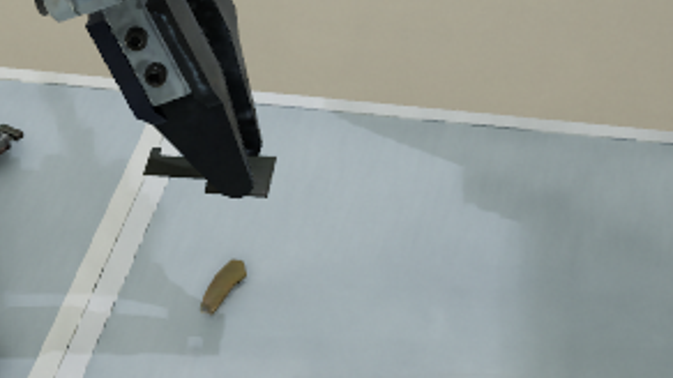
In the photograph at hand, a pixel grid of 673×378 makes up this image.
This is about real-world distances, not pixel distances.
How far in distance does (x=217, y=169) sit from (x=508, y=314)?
10.7 cm

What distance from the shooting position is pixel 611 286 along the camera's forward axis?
66.0cm

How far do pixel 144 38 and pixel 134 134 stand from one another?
0.174m

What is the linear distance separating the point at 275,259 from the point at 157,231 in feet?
0.115

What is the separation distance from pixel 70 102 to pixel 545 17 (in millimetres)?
486

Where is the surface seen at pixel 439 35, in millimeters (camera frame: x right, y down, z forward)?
(50, -75, 1197)

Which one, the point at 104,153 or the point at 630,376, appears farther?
the point at 104,153

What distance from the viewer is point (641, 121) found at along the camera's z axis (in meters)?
1.209

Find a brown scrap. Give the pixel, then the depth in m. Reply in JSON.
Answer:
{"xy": [220, 286], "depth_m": 0.656}

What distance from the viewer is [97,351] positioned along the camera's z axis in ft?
2.078

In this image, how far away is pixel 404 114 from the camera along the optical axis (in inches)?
28.84

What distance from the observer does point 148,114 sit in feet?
1.850

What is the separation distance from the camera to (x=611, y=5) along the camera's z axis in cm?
117.6

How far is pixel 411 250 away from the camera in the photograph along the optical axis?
67.4 cm

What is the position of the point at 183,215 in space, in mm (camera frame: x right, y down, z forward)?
(-43, 7, 687)

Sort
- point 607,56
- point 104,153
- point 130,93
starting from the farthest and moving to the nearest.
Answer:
1. point 607,56
2. point 104,153
3. point 130,93

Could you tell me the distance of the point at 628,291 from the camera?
0.659 metres

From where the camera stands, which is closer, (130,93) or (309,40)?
(130,93)
